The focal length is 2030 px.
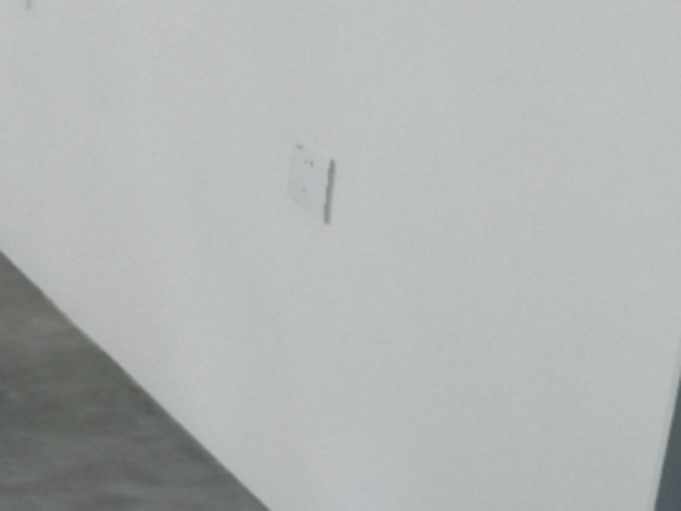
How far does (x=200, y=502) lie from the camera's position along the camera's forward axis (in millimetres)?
2782

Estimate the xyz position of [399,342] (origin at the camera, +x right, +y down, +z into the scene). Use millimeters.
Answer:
(71, 105, 2463)

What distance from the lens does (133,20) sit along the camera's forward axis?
2900 millimetres

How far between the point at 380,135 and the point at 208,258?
19.14 inches

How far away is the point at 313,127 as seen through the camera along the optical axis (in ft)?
8.35

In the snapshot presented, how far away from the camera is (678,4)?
1973 mm

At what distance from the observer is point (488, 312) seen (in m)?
2.31

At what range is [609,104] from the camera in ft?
6.82

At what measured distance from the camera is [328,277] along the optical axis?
2.57 m

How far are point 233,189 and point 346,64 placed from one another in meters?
0.34

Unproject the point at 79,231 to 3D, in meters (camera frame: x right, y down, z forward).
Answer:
(-0.408, -0.037, 3.159)

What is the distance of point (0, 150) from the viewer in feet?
11.03

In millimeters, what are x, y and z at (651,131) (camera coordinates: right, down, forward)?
(307, -123, 2033)

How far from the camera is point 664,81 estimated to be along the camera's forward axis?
2.01 m
